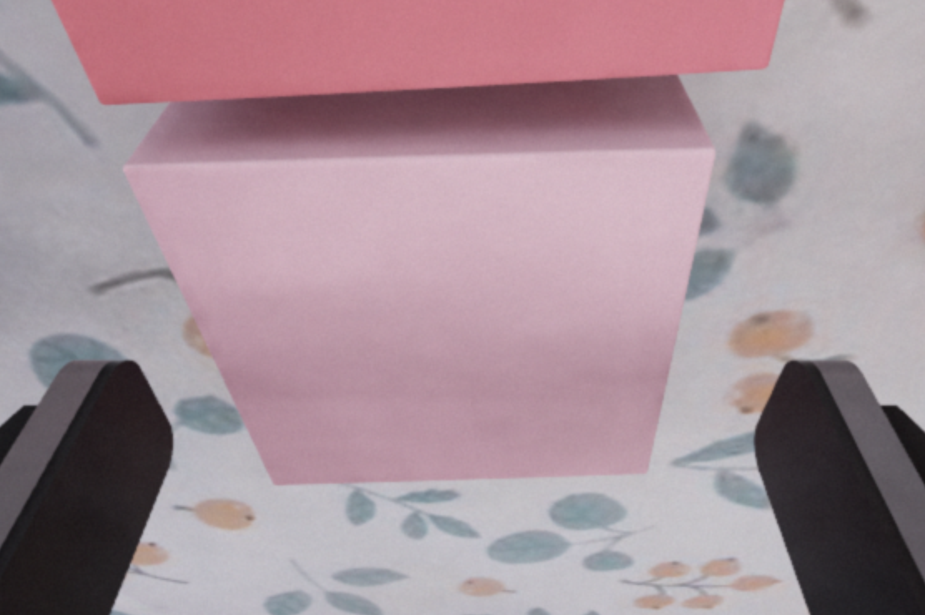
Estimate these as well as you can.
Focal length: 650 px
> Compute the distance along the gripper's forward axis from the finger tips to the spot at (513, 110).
Around 12 mm to go.
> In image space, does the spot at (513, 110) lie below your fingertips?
No.
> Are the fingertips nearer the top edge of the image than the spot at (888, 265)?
No.
